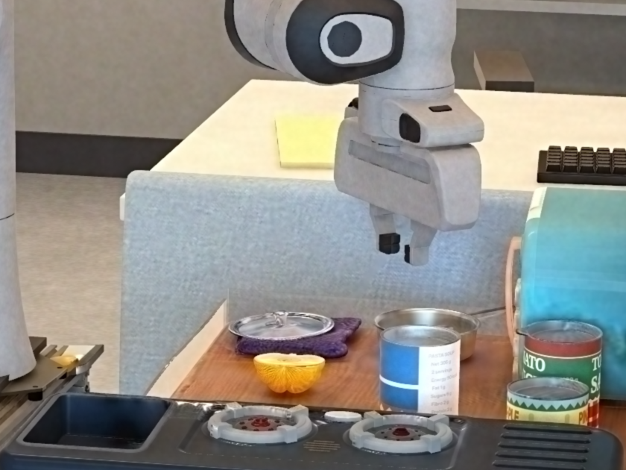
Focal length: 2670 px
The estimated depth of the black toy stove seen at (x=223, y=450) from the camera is 2.0 m.
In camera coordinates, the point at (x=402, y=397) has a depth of 2.2 m.
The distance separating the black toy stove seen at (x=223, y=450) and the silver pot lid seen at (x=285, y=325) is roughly 0.5 m.
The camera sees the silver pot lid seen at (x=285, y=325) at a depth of 2.5 m.
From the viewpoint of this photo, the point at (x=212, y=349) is 2.5 m away.
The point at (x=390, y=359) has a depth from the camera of 2.2 m.
